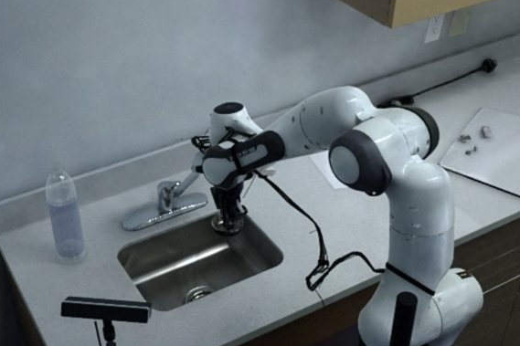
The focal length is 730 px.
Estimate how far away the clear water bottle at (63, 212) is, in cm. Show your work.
Actual size: about 7.3 cm
Edge pixels: (49, 215), (79, 209)
Size in pixels = sqrt((79 - 49)^2 + (215 - 209)^2) = 31 px
Distance from the camera = focal length * actual size / size in pixels = 730 * 7.3 / 31 = 171.9 cm
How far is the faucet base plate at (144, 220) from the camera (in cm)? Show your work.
Actual size: about 25.6 cm
Edge pixels: (122, 225), (206, 195)
Size in pixels = sqrt((206 - 122)^2 + (225 - 195)^2) = 89 px
Distance from the camera = focal length * actual size / size in pixels = 730 * 25.6 / 89 = 210.0 cm
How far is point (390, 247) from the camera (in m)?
1.30
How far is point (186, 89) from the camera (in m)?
2.01
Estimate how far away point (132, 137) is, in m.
2.01
